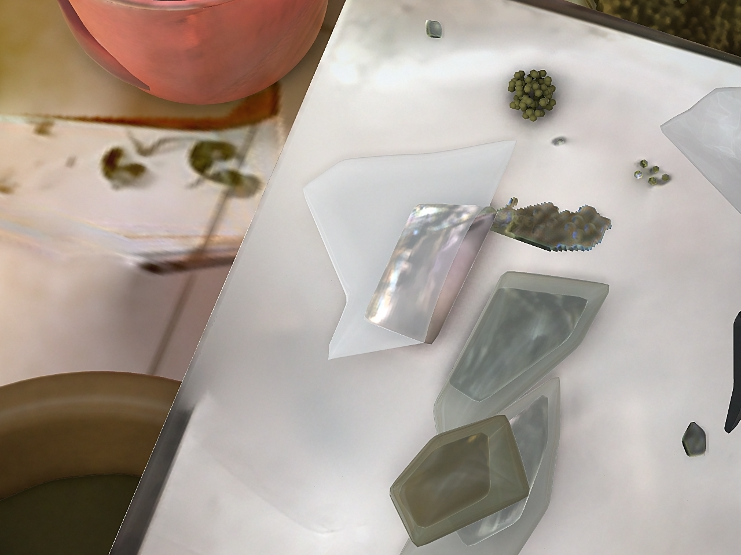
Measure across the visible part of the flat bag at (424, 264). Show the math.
True size: about 11.6 cm
Endpoints: (408, 154), (435, 338)
Apparent size = sqrt((435 - 408)^2 + (338 - 154)^2) = 186 px
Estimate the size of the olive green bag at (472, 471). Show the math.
True size: about 7.7 cm
Endpoints: (394, 506), (519, 450)
Apparent size = sqrt((519 - 394)^2 + (506 - 450)^2) = 137 px
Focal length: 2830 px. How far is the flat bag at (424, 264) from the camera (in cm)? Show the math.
Depth = focal length * true size / apparent size = 2830 * 11.6 / 186 = 176.5 cm
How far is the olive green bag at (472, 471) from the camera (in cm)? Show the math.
Depth = focal length * true size / apparent size = 2830 * 7.7 / 137 = 159.1 cm
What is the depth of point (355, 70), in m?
1.728
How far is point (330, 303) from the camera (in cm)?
167.9
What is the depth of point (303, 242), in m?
1.692
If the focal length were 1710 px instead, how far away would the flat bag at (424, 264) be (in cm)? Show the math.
Depth = focal length * true size / apparent size = 1710 * 11.6 / 186 = 106.6 cm
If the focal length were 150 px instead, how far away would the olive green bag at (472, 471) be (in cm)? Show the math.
Depth = focal length * true size / apparent size = 150 * 7.7 / 137 = 8.4 cm
